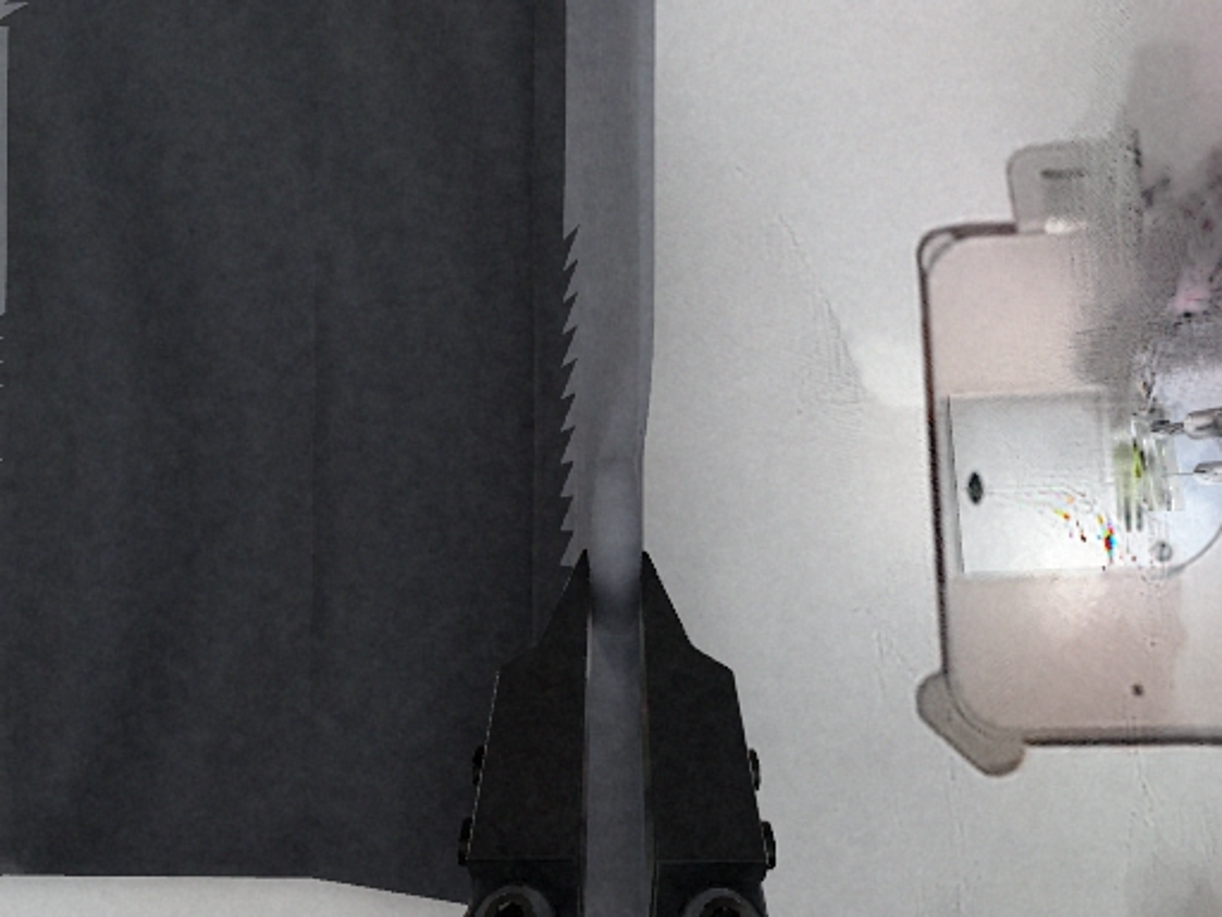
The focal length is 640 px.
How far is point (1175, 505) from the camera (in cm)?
21.5
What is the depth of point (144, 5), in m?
0.246
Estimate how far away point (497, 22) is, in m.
0.226
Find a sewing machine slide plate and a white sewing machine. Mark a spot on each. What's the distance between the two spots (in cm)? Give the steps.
Sewing machine slide plate: at (1048, 469), depth ≈ 22.3 cm
White sewing machine: at (1151, 440), depth ≈ 21.9 cm
Gap across the image ≈ 3.4 cm
Depth gap = 22.3 - 21.9 = 0.4 cm
Total distance = √(gap across the image² + depth gap²) = √(3.4² + 0.4²) = 3.4 cm
